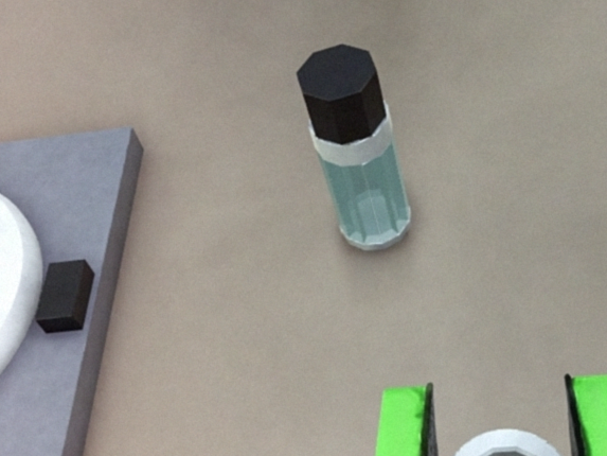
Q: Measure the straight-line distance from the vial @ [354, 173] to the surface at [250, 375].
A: 7.7cm
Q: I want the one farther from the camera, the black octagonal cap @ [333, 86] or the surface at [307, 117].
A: the surface at [307, 117]
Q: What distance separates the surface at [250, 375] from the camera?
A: 32.2cm
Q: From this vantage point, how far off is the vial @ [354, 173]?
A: 31.1cm
